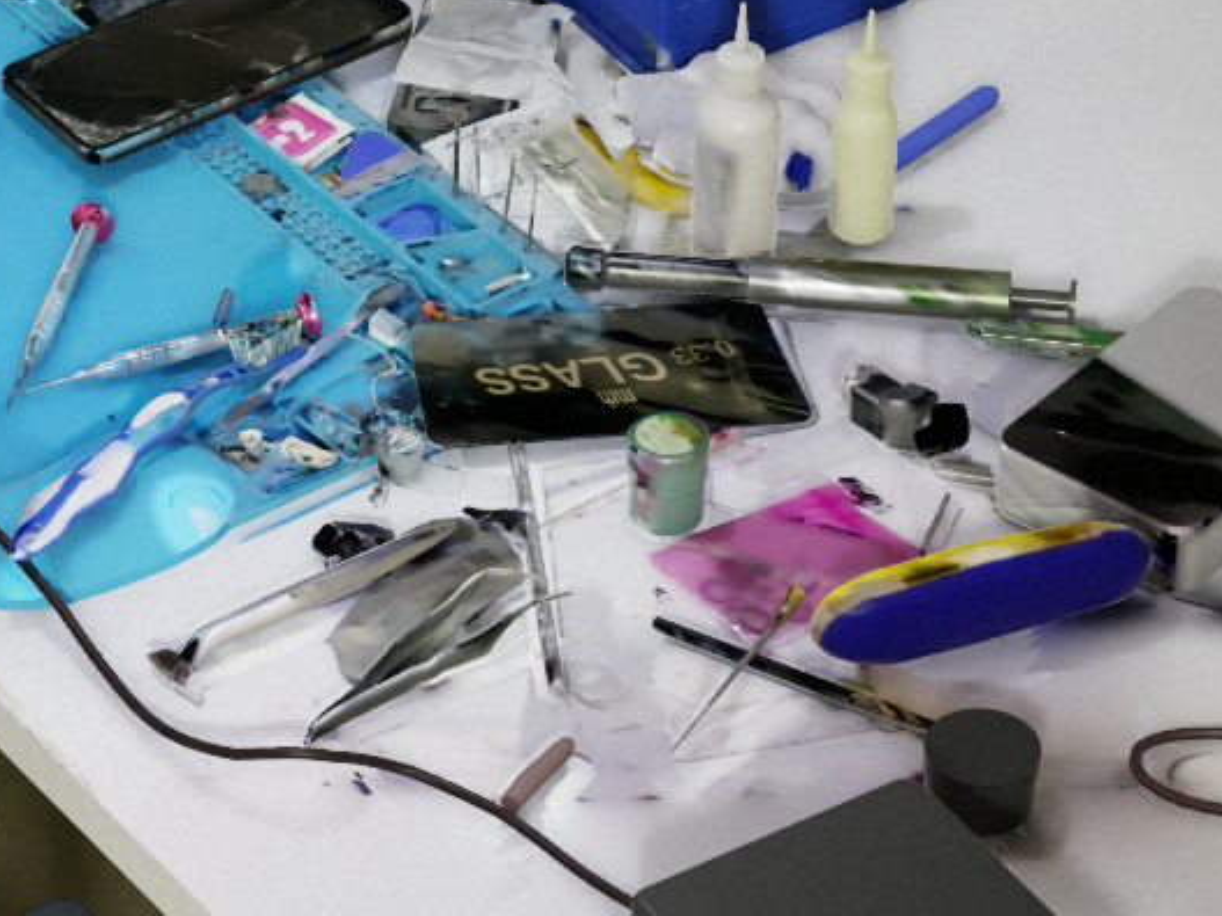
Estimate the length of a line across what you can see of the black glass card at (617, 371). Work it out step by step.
Real size ≈ 14.7 cm
Opposite edges: (417, 387), (787, 359)
Apparent size = √((787 - 417)² + (387 - 359)²) = 371 px
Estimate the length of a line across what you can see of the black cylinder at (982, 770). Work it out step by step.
Real size ≈ 4.8 cm
Opposite edges: (982, 707), (982, 836)
Apparent size = 836 - 707 = 129 px
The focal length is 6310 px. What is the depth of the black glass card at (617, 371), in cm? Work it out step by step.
Depth = focal length · real size / apparent size = 6310 · 14.7 / 371 = 250.0 cm
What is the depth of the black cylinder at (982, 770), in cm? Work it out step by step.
Depth = focal length · real size / apparent size = 6310 · 4.8 / 129 = 234.8 cm
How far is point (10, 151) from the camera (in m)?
2.57
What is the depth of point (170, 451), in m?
2.39
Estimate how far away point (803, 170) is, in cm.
254.2
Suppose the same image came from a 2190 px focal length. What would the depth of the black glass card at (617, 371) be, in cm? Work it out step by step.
Depth = focal length · real size / apparent size = 2190 · 14.7 / 371 = 86.8 cm
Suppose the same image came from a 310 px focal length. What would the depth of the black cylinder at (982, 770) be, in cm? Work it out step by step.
Depth = focal length · real size / apparent size = 310 · 4.8 / 129 = 11.5 cm
